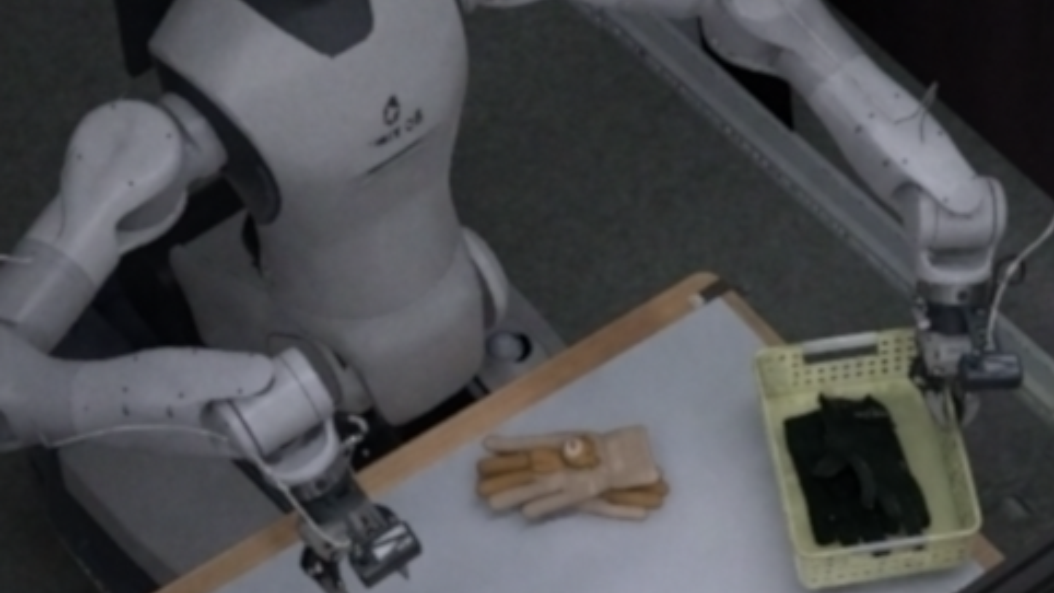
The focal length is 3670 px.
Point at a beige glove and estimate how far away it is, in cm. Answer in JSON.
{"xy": [589, 469], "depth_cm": 408.1}
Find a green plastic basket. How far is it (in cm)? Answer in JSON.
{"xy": [939, 451], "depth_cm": 410.2}
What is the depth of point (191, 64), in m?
3.787
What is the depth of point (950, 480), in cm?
406.5
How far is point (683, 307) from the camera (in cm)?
431.0
